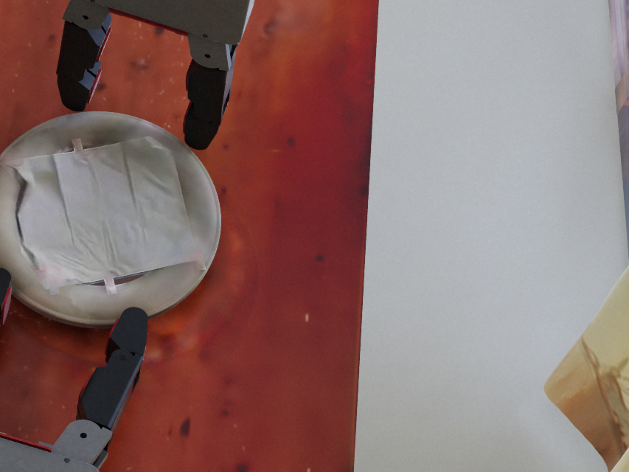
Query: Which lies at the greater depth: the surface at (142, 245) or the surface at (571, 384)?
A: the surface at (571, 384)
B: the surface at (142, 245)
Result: A
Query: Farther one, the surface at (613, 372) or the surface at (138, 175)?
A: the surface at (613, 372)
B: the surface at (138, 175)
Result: A
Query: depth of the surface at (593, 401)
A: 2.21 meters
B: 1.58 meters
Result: A
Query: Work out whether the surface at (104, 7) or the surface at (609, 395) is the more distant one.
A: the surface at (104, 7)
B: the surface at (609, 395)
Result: B
